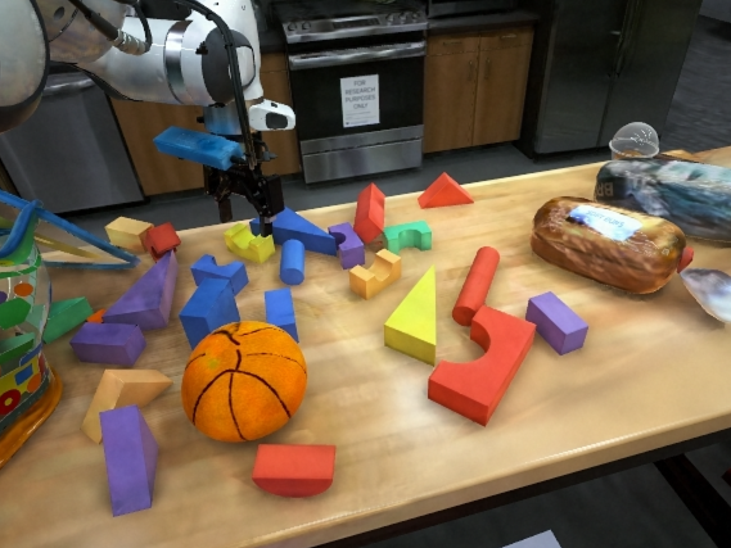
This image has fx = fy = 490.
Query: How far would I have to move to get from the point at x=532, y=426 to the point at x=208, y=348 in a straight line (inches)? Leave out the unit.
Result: 14.4
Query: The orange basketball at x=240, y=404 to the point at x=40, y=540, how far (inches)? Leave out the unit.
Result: 8.9
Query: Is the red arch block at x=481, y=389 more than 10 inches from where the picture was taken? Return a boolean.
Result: True
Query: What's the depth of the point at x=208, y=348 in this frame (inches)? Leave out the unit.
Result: 20.8
